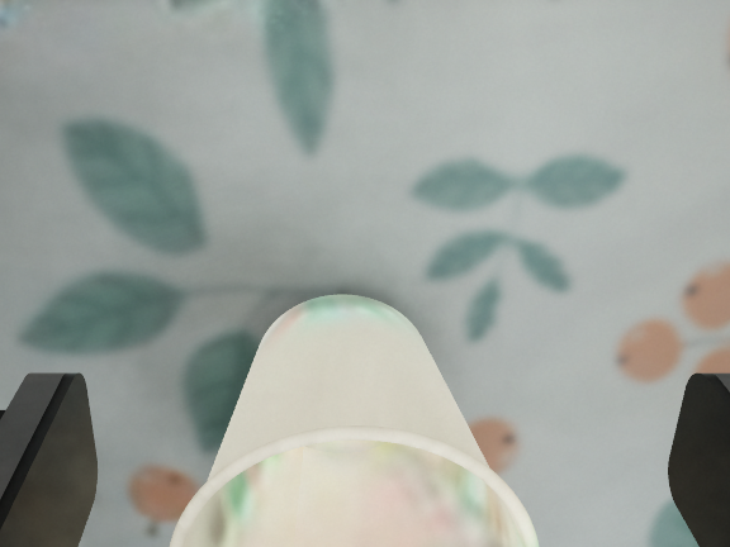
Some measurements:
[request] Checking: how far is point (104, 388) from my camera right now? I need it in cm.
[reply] That's 24.3 centimetres.
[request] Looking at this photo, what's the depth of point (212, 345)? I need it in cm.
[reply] 23.9 centimetres, roughly.
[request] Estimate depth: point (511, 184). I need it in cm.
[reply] Close to 22.3 centimetres.
